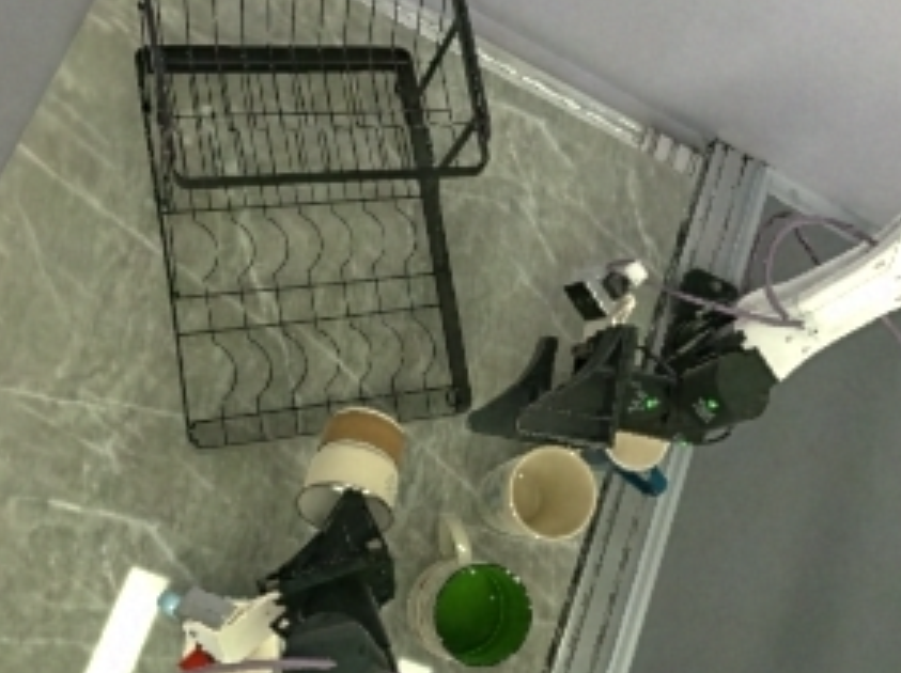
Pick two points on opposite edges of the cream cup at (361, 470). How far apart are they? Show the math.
True size ~ 6.7 cm
Edges: (311, 463), (396, 475)
Size in pixels = sqrt((396 - 311)**2 + (475 - 463)**2) = 86 px
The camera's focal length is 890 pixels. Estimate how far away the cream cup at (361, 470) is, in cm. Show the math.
Depth = focal length * true size / size in pixels = 890 * 6.7 / 86 = 69.3 cm
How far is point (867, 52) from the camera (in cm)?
96.3
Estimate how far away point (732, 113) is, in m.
1.14
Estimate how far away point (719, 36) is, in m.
1.01
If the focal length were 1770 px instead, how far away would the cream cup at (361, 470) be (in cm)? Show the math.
Depth = focal length * true size / size in pixels = 1770 * 6.7 / 86 = 137.9 cm
